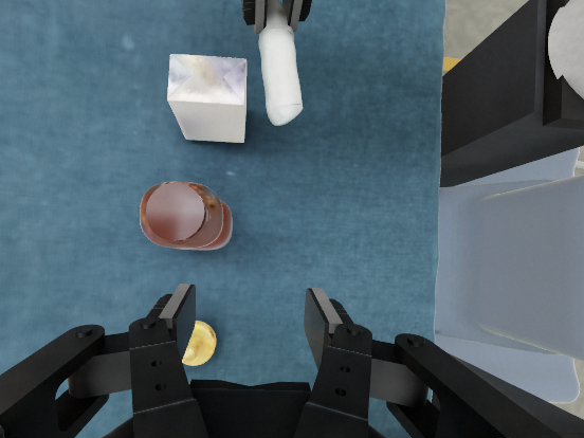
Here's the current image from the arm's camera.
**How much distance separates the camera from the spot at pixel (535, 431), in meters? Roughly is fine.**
0.07 m

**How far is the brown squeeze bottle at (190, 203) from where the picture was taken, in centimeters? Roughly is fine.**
20 cm

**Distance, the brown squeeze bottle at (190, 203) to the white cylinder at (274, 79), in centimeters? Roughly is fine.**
9 cm

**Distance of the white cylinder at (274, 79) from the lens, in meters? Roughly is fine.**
0.20 m

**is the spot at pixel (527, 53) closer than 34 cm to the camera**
no

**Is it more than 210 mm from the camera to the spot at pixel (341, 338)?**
no

